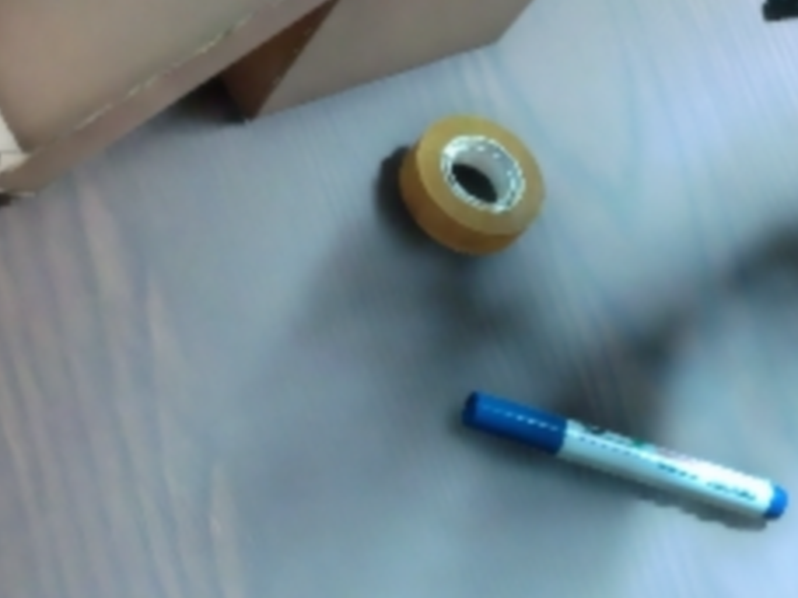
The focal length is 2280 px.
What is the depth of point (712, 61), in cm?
102.4
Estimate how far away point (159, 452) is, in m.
0.80
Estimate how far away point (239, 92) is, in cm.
87.4
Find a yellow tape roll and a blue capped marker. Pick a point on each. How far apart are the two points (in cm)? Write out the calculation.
Yellow tape roll: pixel (509, 155), depth: about 91.4 cm
Blue capped marker: pixel (586, 445), depth: about 87.6 cm
Difference across the image: about 12.0 cm
Depth difference = 91.4 - 87.6 = 3.8 cm
Straight-line distance = sqrt(difference across the image^2 + depth difference^2) = sqrt(12.0^2 + 3.8^2) = 12.6 cm
